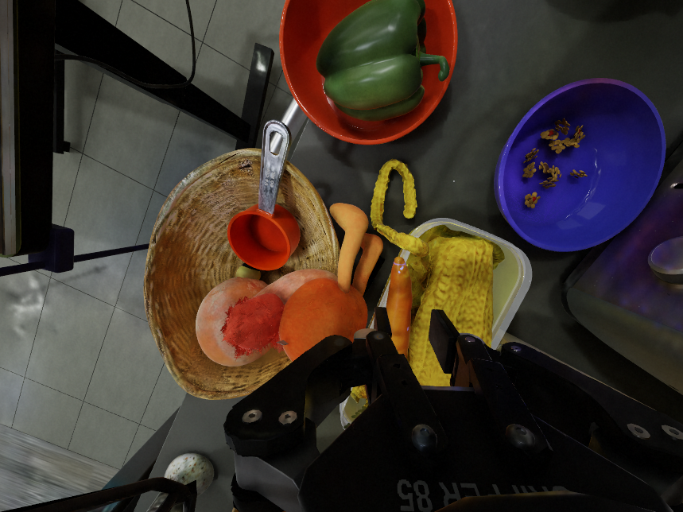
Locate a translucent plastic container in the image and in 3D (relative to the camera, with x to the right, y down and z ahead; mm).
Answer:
[511,292], at (160, 35, 224)

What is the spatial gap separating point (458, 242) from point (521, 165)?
0.119 meters

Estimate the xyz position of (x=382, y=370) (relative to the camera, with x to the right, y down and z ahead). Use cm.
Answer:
(1.5, 4.0, 8.6)

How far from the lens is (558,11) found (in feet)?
0.762

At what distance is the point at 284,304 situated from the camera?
21.2cm

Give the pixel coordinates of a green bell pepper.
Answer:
[383, 73]

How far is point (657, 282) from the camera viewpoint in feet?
0.571

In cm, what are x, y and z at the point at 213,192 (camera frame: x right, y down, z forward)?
(-11.1, -5.5, 24.6)

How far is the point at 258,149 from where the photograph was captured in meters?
0.209

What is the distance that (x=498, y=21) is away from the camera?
23.9cm

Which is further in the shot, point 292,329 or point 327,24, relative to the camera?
point 327,24

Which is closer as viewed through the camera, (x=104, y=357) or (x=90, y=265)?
(x=90, y=265)

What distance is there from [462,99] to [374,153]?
0.322 feet

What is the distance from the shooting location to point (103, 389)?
1411 millimetres

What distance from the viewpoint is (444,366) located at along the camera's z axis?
0.125 m

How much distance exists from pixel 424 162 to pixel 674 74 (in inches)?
9.75

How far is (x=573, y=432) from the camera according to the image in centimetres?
7.9

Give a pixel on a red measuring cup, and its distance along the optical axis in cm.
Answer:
[259,238], 28.2 cm

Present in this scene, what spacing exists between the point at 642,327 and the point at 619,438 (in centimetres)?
18.2
